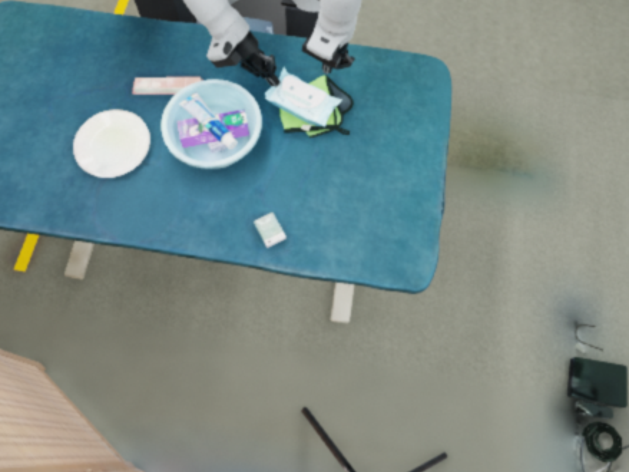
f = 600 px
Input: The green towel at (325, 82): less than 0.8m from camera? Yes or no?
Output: No.
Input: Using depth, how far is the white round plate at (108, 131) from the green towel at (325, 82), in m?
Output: 0.61m.
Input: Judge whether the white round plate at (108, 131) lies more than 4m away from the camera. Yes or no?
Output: No.
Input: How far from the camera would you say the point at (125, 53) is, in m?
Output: 1.70m.
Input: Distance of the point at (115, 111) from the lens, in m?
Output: 1.61m.
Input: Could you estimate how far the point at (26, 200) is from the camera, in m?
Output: 1.55m.
